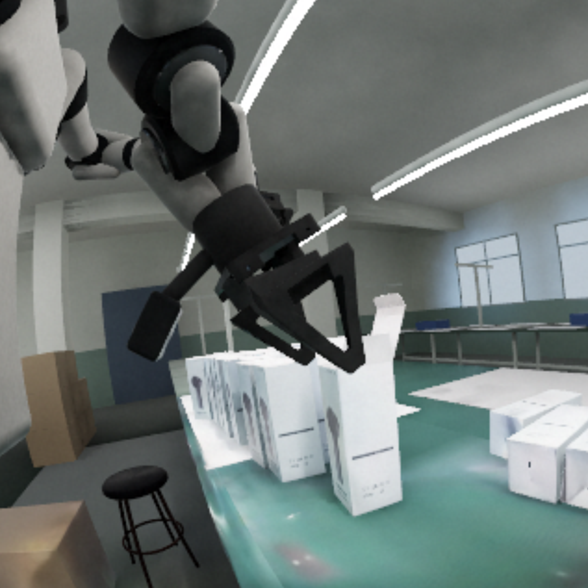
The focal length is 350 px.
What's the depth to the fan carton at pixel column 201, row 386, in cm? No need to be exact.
Approx. 94 centimeters

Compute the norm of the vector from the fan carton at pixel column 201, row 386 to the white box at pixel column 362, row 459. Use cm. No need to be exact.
Approx. 69 centimeters

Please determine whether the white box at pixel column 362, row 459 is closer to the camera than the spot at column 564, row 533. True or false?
False

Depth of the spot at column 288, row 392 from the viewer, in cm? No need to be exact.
Approx. 48 centimeters

